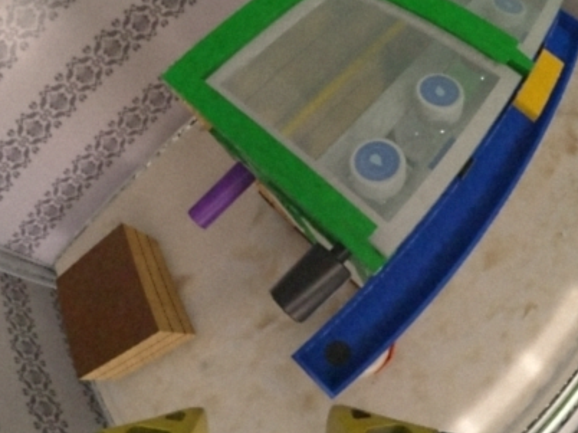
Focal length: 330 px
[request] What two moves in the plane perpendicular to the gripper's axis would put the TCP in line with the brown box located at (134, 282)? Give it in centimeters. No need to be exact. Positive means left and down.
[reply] 17, 11
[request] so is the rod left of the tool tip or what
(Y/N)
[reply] Y.
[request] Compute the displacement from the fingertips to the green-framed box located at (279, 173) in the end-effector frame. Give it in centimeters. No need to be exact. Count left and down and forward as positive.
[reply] -1, -6, 8
